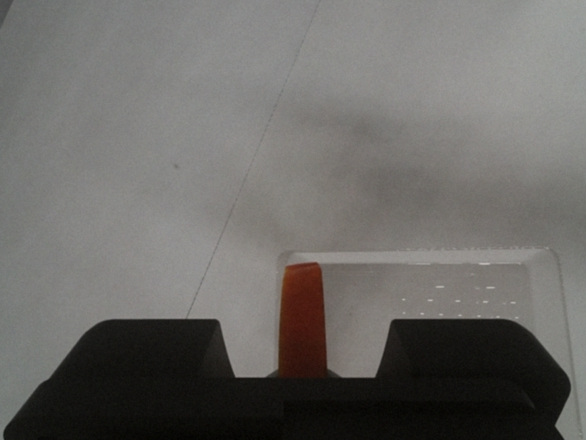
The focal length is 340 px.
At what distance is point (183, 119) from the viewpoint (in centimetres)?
42.3

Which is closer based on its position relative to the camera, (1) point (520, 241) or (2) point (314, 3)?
(1) point (520, 241)

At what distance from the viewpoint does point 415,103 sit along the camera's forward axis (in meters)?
0.323

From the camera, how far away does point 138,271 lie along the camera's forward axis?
0.404 meters

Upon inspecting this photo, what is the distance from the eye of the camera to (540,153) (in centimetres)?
27.9

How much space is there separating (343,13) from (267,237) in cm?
25.2

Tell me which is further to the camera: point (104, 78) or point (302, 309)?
point (104, 78)

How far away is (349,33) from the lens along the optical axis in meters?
0.362

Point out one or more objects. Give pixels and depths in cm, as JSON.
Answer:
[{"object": "bread slice", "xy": [299, 329], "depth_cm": 13.4}]

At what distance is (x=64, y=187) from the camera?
478mm

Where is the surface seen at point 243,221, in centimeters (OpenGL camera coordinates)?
(-5.3, -0.1, -36.6)

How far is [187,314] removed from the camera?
0.370 m

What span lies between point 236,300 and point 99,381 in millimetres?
320

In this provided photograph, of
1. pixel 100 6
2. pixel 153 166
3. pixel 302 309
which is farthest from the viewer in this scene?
pixel 100 6

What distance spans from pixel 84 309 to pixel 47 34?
1.497 feet

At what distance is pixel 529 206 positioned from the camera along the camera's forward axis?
27.5 cm

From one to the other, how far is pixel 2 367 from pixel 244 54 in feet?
1.678

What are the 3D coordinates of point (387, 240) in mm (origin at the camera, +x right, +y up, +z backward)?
(84, -18, -310)
